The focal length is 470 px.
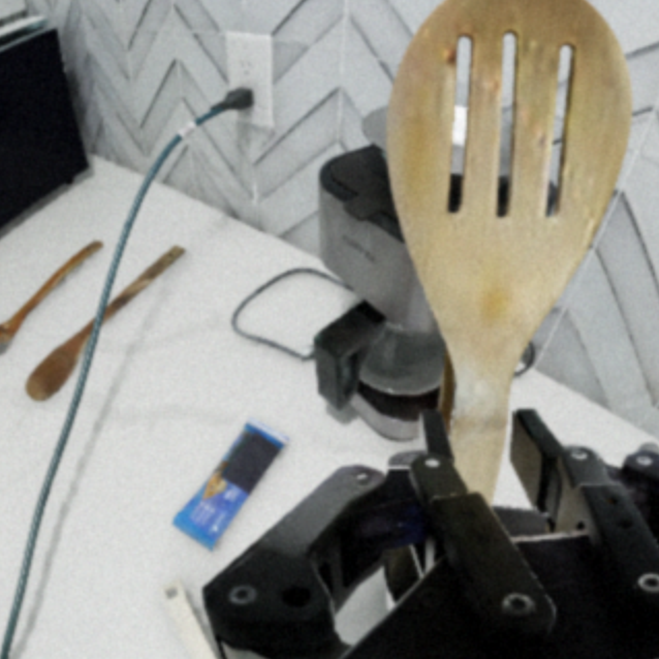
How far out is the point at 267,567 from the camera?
0.261ft

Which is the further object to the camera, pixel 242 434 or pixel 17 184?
pixel 17 184

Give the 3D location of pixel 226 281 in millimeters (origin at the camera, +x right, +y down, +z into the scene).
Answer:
(-141, -65, 628)

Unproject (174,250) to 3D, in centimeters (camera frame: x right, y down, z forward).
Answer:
(-23.1, -11.8, 66.7)

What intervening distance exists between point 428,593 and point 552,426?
1.517 ft

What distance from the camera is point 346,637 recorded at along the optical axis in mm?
335

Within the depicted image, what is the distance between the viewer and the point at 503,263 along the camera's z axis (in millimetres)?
123

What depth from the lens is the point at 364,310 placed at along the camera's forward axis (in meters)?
0.388

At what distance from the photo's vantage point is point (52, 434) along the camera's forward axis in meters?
0.470

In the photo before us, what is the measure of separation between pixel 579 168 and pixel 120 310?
0.603 metres

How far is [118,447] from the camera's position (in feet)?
1.512

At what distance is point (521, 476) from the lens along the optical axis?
5.54 inches

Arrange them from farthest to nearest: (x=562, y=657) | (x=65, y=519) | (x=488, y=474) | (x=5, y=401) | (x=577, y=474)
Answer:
(x=5, y=401), (x=65, y=519), (x=488, y=474), (x=577, y=474), (x=562, y=657)

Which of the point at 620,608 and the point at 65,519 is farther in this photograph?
the point at 65,519

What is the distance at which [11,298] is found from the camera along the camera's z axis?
0.626m

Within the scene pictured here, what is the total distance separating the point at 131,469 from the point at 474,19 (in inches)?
18.85

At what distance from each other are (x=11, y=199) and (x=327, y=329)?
2.393ft

